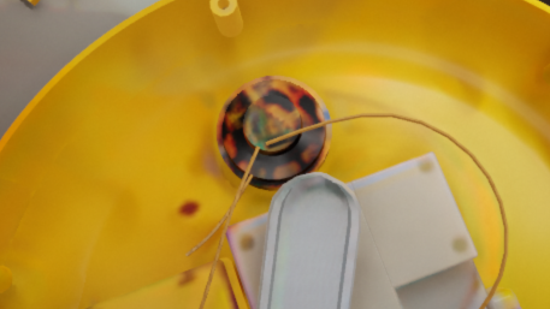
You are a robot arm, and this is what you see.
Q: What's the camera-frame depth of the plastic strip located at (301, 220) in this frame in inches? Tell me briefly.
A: 4.2 in or so.
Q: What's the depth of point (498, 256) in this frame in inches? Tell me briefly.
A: 5.1 in or so.
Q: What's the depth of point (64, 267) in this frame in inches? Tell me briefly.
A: 5.3 in or so.
